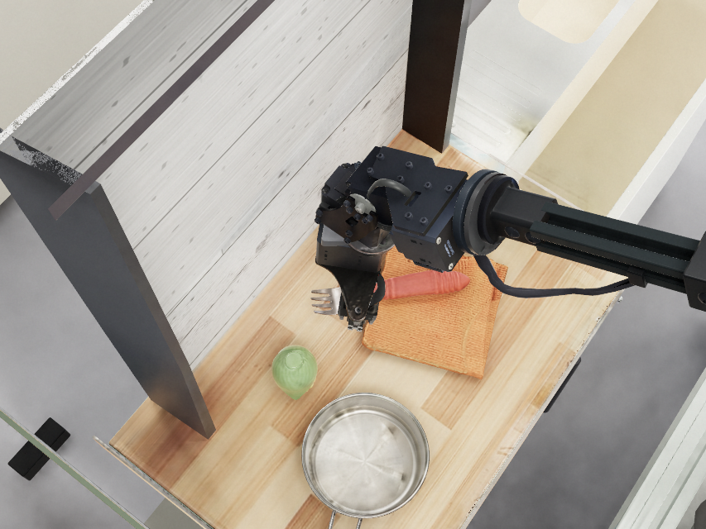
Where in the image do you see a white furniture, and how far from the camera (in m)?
(661, 169), 1.062 m

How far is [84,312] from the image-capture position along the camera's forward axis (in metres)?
1.348

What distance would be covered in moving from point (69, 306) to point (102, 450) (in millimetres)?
218

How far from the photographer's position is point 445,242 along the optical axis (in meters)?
0.511

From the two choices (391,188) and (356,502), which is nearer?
(391,188)

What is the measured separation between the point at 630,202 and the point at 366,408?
359mm

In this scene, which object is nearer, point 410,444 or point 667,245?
point 667,245

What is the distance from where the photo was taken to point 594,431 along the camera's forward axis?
1271 millimetres

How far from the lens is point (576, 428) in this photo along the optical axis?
50.10 inches

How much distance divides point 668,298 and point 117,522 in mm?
815

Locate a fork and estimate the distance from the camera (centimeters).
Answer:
(415, 280), 78.3 centimeters

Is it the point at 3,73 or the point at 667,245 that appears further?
the point at 3,73

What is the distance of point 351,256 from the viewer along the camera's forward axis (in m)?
0.640

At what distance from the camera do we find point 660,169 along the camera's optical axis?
1.042 m

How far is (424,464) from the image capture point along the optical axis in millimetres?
716

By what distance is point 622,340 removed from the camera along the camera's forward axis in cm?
132.5

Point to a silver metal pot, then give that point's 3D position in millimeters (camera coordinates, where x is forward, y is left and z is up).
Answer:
[352, 446], at (746, 1, -143)

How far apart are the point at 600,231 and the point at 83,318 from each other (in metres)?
1.004

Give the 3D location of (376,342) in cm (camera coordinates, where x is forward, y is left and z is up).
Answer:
(77.3, -1.9, -6.4)

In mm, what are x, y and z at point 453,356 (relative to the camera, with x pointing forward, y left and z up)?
(769, -81, -75)
